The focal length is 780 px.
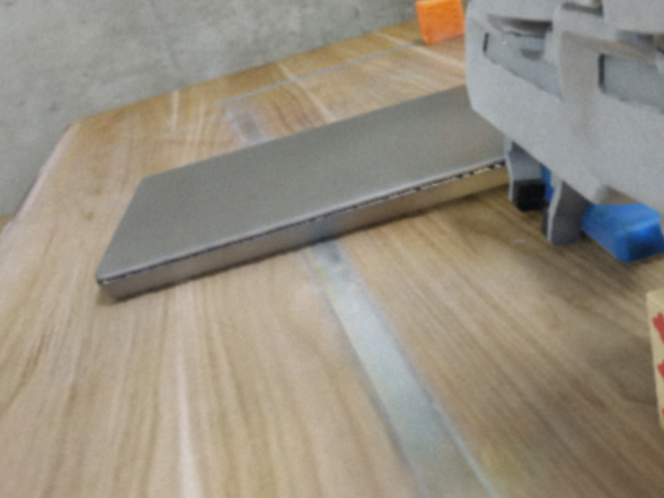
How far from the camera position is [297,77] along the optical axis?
1112 mm

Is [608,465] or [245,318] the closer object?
[608,465]

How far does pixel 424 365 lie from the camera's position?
14.06 inches

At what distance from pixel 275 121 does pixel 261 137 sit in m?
0.058

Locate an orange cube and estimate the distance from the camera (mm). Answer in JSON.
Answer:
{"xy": [437, 21], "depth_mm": 1055}

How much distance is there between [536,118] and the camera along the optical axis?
402mm

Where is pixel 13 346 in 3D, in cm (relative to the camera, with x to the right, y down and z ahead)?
(-20.2, 6.2, 51.2)

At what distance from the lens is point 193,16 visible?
1274 mm

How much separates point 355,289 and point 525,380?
0.145 meters

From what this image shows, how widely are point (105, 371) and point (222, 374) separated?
8.0cm

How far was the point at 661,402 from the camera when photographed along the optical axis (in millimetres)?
267

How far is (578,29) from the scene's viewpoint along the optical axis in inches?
9.97

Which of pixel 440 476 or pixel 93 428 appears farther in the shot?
pixel 93 428

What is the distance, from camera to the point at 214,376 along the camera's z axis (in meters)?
0.404

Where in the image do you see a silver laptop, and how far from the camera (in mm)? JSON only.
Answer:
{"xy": [408, 162], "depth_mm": 553}

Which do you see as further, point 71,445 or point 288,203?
point 288,203

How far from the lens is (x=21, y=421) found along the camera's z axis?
0.418m

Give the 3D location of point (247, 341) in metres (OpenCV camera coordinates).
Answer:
(-0.046, 0.051, 0.428)

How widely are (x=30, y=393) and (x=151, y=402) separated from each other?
9.0 cm
